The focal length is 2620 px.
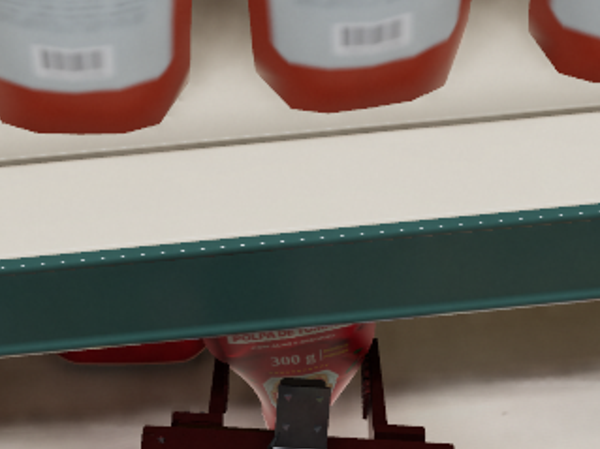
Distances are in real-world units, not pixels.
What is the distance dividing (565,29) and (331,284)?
0.476 feet

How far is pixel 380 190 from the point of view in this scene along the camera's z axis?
108.4 centimetres

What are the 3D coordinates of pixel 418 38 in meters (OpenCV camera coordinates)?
(0.049, -0.076, 1.075)

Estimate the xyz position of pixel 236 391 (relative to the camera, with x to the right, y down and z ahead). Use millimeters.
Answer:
(-37, 96, 1510)

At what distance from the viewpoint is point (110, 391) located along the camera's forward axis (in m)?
1.509

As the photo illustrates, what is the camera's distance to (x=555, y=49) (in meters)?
1.107

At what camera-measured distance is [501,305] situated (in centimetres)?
113.7

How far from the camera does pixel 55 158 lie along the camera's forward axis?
3.592ft

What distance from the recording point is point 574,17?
42.71 inches

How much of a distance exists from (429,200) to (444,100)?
5.0 centimetres

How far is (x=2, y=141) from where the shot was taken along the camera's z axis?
109.6 cm

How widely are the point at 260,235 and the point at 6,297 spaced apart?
10.9 centimetres

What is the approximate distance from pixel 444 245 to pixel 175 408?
44.3 centimetres

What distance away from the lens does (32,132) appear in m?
1.099

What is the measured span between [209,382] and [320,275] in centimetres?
42.2

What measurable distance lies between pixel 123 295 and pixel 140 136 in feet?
0.221

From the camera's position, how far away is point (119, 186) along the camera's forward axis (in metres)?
1.083

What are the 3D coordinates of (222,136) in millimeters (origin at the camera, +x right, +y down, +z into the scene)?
(-32, -37, 1099)
